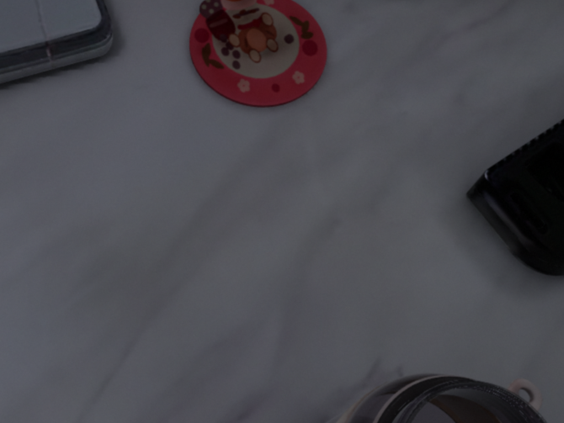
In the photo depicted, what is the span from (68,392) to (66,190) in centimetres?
14.1

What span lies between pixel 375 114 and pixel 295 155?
0.07 m

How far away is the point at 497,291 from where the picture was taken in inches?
18.53

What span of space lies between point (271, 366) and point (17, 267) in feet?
0.60

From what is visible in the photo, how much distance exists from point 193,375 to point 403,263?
0.548 feet

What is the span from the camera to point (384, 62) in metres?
0.54

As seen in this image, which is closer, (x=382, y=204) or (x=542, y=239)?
(x=542, y=239)

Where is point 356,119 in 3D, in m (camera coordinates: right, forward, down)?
(0.058, 0.516, -0.072)

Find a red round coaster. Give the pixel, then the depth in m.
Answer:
(276, 35), 0.536 m

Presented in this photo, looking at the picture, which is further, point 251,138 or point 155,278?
point 251,138

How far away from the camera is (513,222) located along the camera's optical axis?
46.4 cm

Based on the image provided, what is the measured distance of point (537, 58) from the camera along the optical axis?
56.3 cm

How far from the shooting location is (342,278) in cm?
46.1

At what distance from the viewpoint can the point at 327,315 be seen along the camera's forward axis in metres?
0.45

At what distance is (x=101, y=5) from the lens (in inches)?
19.90

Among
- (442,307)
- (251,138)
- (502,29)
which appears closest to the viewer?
(442,307)

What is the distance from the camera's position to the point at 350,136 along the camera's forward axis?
0.51m

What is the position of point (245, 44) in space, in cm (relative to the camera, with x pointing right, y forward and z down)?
(-2.9, 52.9, -13.4)
